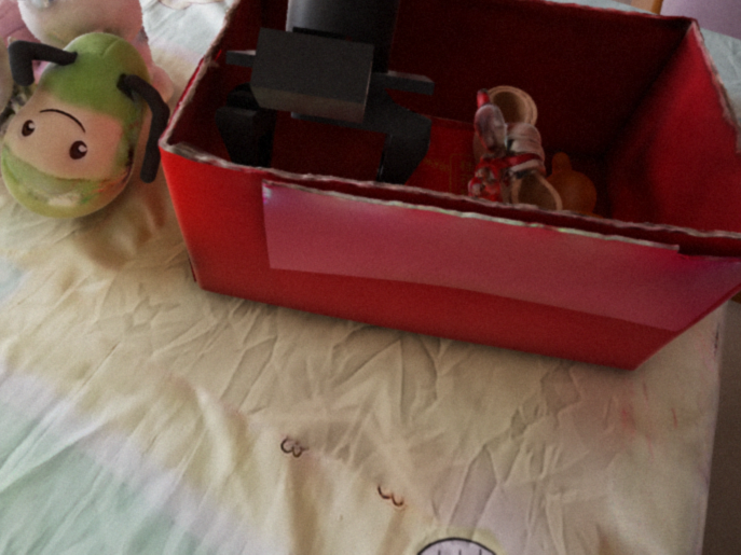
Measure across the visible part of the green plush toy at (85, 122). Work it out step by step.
Actual size ≈ 11.3 cm
Opposite edges: (79, 216), (92, 33)
Size in pixels = sqrt((92 - 79)^2 + (216 - 33)^2) = 183 px
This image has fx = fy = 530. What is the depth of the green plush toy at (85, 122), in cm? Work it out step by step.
Distance = focal length * actual size / size in pixels = 530 * 11.3 / 183 = 32.7 cm
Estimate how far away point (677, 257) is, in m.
0.22
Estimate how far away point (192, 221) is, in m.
0.27
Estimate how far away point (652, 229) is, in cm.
22.5
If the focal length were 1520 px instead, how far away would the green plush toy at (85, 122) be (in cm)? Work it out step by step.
Distance = focal length * actual size / size in pixels = 1520 * 11.3 / 183 = 93.9 cm
